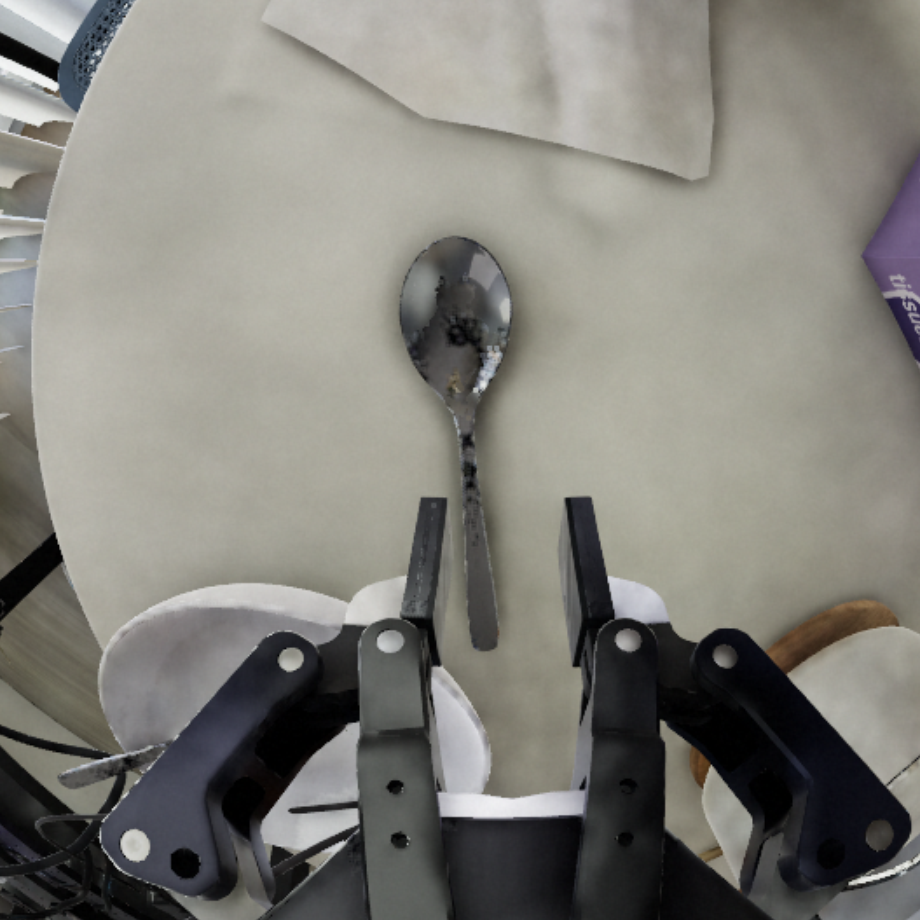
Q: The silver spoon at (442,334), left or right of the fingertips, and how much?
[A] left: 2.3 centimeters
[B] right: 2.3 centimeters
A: A
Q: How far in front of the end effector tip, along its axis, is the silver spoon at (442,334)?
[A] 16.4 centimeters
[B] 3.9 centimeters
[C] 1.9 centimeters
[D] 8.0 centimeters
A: D
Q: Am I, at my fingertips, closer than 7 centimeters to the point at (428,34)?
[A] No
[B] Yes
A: A
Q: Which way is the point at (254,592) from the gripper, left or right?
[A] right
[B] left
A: B
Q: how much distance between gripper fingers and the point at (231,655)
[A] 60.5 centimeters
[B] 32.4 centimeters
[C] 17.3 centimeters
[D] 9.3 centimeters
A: C
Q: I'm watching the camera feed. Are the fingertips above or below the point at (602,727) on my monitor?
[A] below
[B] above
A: B
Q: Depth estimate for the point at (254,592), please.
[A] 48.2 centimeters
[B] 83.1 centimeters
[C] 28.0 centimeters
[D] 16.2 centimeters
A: D
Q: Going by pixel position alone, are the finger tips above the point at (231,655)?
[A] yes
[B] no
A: A
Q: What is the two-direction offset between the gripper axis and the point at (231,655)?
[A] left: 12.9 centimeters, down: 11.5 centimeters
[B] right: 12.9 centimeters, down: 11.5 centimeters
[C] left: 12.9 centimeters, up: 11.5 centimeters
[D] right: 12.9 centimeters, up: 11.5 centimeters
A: A
